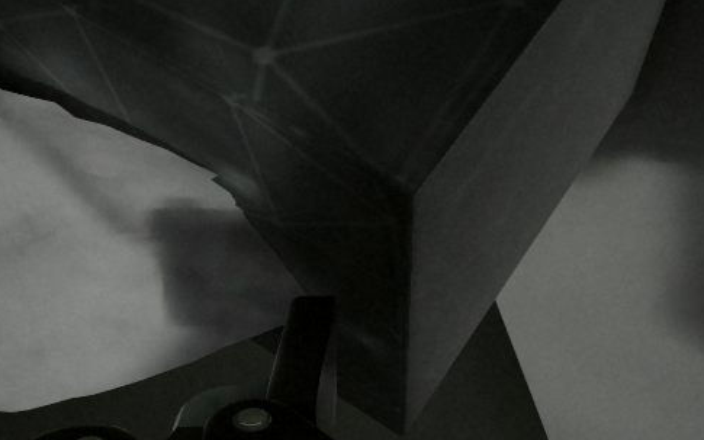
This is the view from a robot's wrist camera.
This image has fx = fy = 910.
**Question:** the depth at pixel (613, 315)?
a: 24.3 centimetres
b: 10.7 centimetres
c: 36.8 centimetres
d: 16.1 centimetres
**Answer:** c

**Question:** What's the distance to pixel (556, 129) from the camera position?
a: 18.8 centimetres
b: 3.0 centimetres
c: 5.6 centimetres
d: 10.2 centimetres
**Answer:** a

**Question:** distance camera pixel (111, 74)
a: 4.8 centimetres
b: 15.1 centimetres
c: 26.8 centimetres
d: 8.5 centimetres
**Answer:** b

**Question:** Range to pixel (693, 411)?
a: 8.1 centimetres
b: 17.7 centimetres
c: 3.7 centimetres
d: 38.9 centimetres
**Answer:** d

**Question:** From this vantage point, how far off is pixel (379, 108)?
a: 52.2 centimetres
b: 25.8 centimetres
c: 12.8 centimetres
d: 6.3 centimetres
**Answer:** c

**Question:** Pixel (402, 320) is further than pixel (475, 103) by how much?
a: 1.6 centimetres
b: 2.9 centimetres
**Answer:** b

